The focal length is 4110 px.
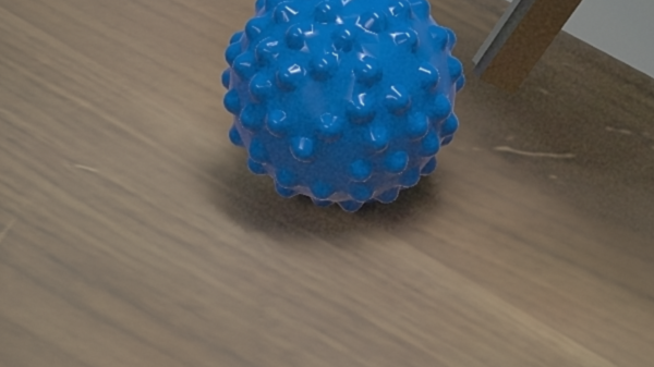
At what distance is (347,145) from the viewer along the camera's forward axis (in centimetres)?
102.6

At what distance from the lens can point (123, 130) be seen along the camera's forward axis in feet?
3.557

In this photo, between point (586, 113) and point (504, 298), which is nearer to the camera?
point (504, 298)

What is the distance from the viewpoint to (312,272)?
1.032m

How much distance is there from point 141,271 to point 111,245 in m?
0.014

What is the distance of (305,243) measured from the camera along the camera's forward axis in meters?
1.043

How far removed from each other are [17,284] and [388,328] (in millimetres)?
93

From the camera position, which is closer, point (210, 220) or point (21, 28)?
point (210, 220)

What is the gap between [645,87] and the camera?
3.646ft

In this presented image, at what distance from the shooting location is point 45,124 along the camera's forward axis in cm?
108.5

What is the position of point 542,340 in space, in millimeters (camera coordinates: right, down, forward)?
(53, 39, 1011)

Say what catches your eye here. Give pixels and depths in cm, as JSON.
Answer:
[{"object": "blue spiky ball", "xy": [295, 78], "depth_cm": 102.3}]

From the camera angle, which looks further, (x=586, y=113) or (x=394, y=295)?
(x=586, y=113)

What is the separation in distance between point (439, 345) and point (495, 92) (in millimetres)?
120

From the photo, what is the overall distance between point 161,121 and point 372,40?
86 mm

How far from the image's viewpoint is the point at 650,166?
107.9cm

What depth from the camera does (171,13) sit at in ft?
3.723

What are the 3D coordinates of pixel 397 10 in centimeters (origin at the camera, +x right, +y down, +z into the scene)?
(1.8, -4.4, 103.2)
